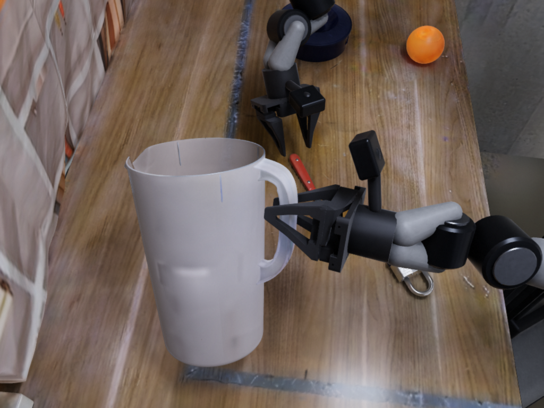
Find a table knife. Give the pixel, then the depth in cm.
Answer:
(307, 183), 90.2 cm

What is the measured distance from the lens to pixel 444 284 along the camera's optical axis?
817mm

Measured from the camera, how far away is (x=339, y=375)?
28.80 inches

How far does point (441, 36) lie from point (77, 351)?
0.89 meters

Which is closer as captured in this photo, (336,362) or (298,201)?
(298,201)

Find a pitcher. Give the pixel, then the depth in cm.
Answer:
[213,177], 54.7 cm

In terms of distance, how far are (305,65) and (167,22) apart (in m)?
0.32

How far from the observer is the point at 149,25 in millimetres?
1133

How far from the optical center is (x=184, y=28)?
3.711 ft

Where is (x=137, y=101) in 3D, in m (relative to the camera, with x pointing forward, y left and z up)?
(1.006, 0.261, 0.198)

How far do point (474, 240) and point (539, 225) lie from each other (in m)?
1.57

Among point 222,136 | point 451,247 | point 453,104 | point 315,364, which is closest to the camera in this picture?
point 451,247

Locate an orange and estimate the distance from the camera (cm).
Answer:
(424, 45), 104.4 cm

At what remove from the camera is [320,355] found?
74.6cm

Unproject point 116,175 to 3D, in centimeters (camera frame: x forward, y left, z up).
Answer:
(90.6, 27.2, 5.0)

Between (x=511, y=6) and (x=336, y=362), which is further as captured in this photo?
(x=511, y=6)

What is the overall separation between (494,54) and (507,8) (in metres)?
0.17

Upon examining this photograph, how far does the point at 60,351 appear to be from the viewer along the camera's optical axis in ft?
2.40

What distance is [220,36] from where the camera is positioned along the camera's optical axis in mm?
1121

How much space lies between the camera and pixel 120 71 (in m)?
1.05
